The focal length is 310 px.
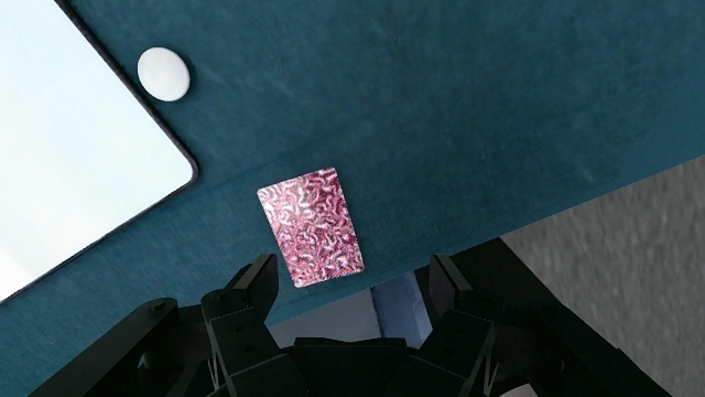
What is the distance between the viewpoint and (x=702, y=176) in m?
0.994

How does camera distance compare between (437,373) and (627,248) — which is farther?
(627,248)

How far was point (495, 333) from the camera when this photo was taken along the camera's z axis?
0.089 metres

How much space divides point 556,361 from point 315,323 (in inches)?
14.82

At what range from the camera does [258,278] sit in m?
0.122

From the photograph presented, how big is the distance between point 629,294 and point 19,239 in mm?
1636

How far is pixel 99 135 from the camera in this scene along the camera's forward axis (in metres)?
0.201

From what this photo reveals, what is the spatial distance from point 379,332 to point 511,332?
0.316m

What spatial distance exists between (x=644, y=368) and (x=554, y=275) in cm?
68.8

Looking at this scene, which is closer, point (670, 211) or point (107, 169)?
point (107, 169)

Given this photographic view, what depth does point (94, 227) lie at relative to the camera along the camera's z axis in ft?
0.740

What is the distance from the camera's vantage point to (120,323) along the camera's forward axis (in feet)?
0.298

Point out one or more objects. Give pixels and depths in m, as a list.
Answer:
- pink patterned card [323,243]: 0.235 m
- small white disc [167,70]: 0.180 m

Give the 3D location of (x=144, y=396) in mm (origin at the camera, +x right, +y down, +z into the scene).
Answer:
(-60, 57, 89)

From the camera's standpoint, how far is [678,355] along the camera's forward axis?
50.24 inches

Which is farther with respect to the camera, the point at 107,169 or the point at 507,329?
the point at 107,169

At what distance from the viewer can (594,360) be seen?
0.247 ft

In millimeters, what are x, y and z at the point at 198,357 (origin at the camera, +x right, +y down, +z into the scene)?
(-51, 53, 102)
